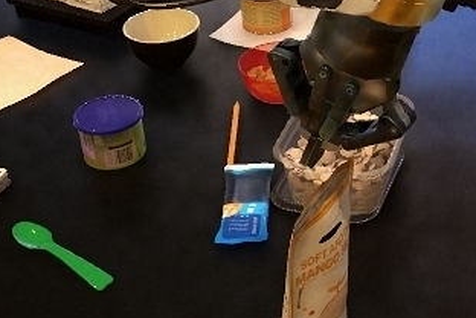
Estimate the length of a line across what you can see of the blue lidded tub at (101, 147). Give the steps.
Actual size ≈ 8.0 cm
Opposite edges: (82, 152), (144, 141)
Size in the image = √((144 - 82)² + (152 - 141)²) = 63 px
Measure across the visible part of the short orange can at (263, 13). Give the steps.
Actual size ≈ 8.3 cm
Opposite edges: (241, 13), (292, 13)
Size in the image = 292 - 241 = 51 px
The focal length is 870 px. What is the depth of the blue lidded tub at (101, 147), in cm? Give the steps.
Depth = focal length · actual size / size in the image = 870 · 8.0 / 63 = 110.5 cm
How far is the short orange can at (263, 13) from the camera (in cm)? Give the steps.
Depth = focal length · actual size / size in the image = 870 · 8.3 / 51 = 141.6 cm
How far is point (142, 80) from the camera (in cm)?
131.1
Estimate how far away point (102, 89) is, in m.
1.293
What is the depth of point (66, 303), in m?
0.930
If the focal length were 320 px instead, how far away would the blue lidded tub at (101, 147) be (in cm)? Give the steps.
Depth = focal length · actual size / size in the image = 320 · 8.0 / 63 = 40.6 cm
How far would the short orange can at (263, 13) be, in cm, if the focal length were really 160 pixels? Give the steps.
Depth = focal length · actual size / size in the image = 160 · 8.3 / 51 = 26.0 cm
